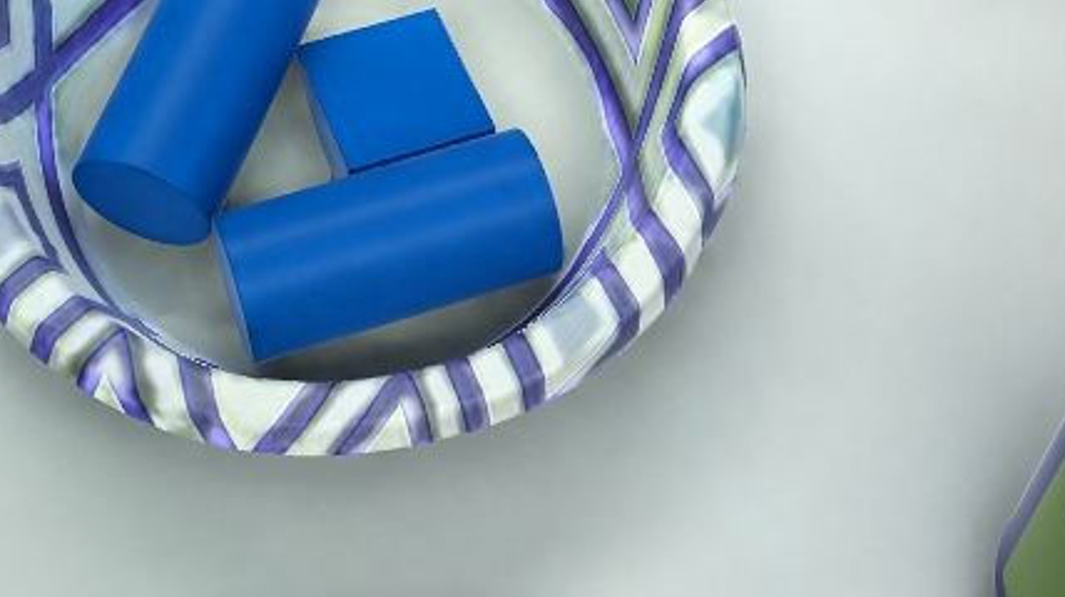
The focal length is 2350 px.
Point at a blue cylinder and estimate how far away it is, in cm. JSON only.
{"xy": [165, 152], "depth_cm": 42.9}
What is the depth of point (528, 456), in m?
0.431
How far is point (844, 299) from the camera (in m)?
0.452
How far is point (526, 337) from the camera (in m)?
0.401
